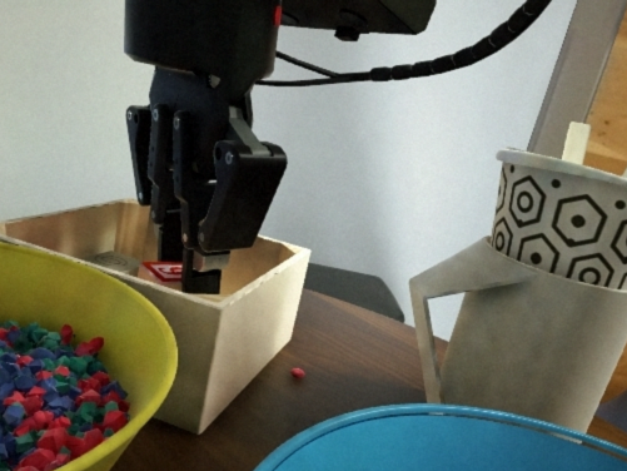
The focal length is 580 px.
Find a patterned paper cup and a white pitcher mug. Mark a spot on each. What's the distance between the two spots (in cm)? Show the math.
Patterned paper cup: at (561, 222), depth ≈ 24.5 cm
White pitcher mug: at (562, 327), depth ≈ 25.3 cm
Offset across the image ≈ 4.5 cm
Depth offset = 25.3 - 24.5 = 0.8 cm
Distance = √(offset across the image² + depth offset²) = √(4.5² + 0.8²) = 4.6 cm
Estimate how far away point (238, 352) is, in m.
0.277
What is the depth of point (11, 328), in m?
0.230
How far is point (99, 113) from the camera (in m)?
1.518
